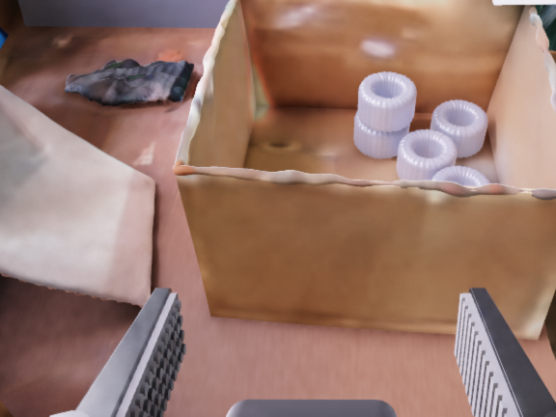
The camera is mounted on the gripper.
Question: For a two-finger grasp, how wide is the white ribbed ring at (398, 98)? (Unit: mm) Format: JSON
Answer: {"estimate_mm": 64}

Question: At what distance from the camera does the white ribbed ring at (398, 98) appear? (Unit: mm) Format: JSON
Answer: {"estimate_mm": 671}

